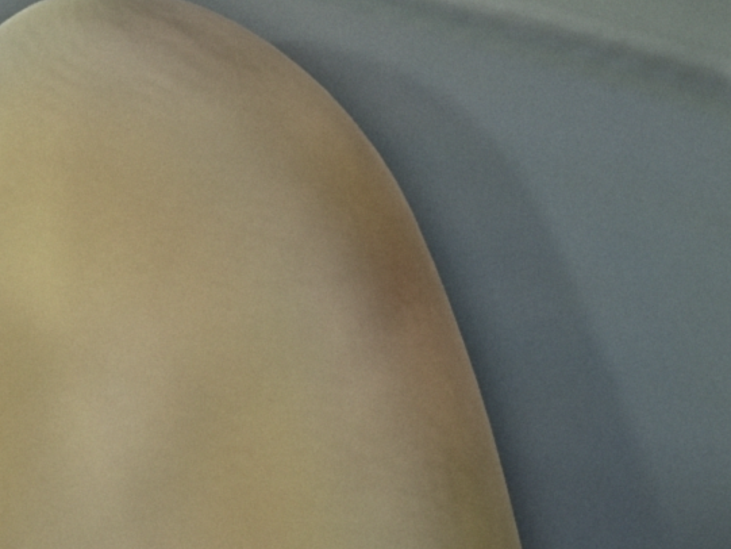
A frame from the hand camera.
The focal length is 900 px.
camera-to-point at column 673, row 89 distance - 12.3 centimeters
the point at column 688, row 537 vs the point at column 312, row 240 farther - The point at column 688, row 537
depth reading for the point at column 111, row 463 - 6.3 centimeters
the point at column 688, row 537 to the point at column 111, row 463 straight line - 6.9 centimeters
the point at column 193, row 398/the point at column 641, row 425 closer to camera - The point at column 193, row 398
